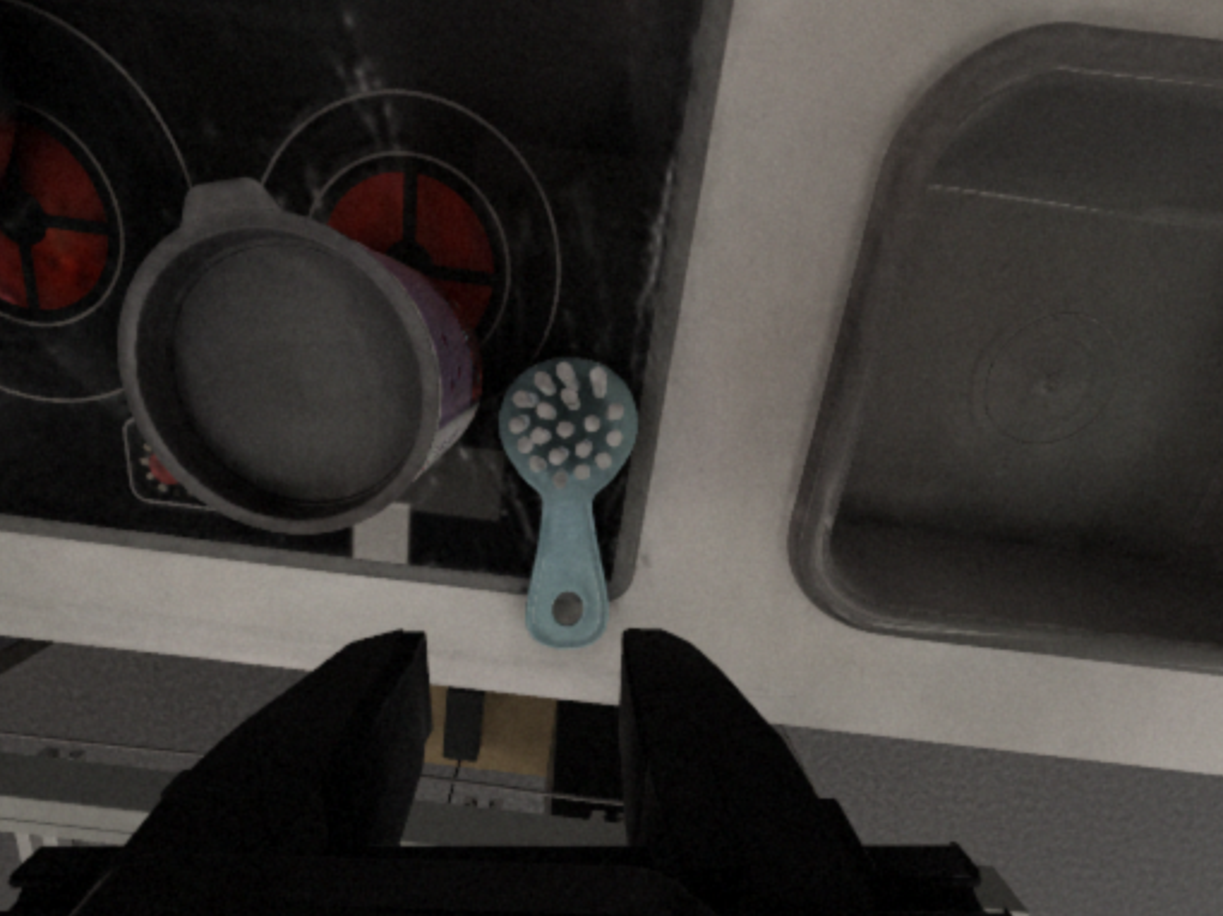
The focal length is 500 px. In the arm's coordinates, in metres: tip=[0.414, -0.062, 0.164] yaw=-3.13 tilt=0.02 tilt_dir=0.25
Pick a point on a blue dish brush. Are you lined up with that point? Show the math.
Blue dish brush: pixel (588, 435)
Spot straight below the gripper: (549, 525)
Gap right in the picture ≈ 0.012 m
Gap up in the picture ≈ 0.032 m
Picture right, in the arm's axes = (cos(yaw), sin(yaw)) = (cos(-3.13), sin(-3.13)) = (-1.000, -0.012)
Picture up, in the arm's axes = (-sin(yaw), cos(yaw)) = (0.012, -1.000)
Move = gap right * picture right + gap up * picture up = 0.012 * (-1.000, -0.012) + 0.032 * (0.012, -1.000) = (-0.012, -0.032) m
Goal = tip + move = (0.414, -0.062) + (-0.012, -0.032) = (0.402, -0.094) m
Distance to move = sqrt((-0.012)^2 + (-0.032)^2) = 0.034 m
Lined up (within 0.02 m)? 0.034 >= 0.02, so no
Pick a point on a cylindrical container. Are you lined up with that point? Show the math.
Cylindrical container: pixel (452, 360)
Spot straight below the gripper: (549, 525)
Gap right in the picture ≈ -0.020 m
Gap up in the picture ≈ 0.054 m
Picture right, in the arm's axes = (cos(yaw), sin(yaw)) = (cos(-3.13), sin(-3.13)) = (-1.000, -0.012)
Picture up, in the arm's axes = (-sin(yaw), cos(yaw)) = (0.012, -1.000)
Move = gap right * picture right + gap up * picture up = -0.020 * (-1.000, -0.012) + 0.054 * (0.012, -1.000) = (0.021, -0.054) m
Goal = tip + move = (0.414, -0.062) + (0.021, -0.054) = (0.435, -0.116) m
Distance to move = sqrt(0.021^2 + (-0.054)^2) = 0.058 m
Lined up (within 0.02 m)? 0.058 >= 0.02, so no
